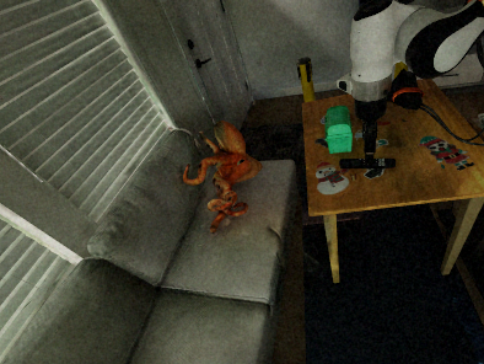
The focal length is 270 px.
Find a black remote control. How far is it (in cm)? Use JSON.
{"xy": [391, 162], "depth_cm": 75.7}
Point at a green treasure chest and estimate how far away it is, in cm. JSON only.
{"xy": [342, 121], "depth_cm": 80.4}
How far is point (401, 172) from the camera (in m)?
0.743
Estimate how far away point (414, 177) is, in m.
0.720
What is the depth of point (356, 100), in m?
0.634
